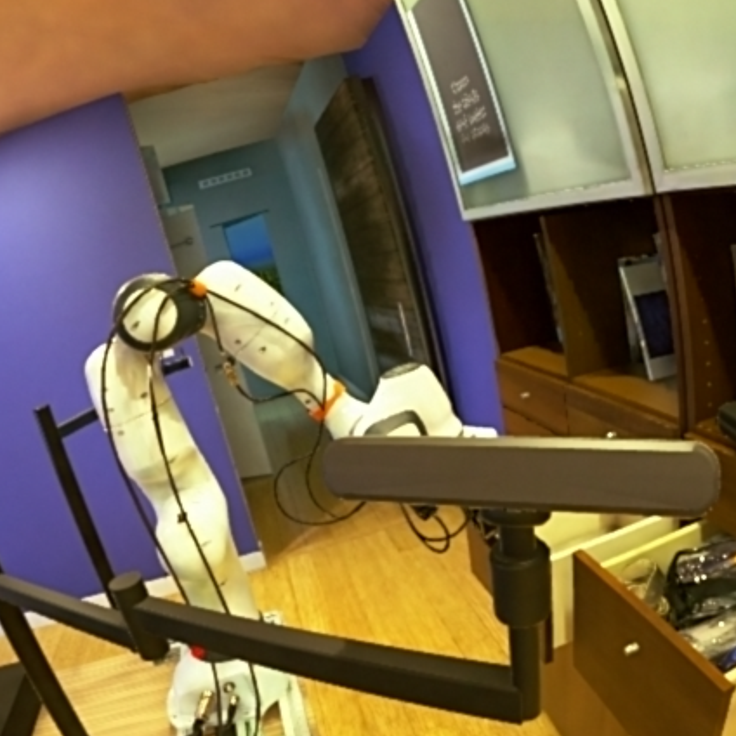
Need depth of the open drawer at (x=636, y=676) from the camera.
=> 0.681 m
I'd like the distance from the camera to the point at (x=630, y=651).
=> 0.670 m
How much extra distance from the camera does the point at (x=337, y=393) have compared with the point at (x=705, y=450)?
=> 0.772 m
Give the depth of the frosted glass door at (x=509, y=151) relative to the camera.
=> 1.143 m
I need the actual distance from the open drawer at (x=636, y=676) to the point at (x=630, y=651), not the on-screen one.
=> 0.049 m
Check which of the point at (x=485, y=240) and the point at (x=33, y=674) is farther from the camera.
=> the point at (x=485, y=240)
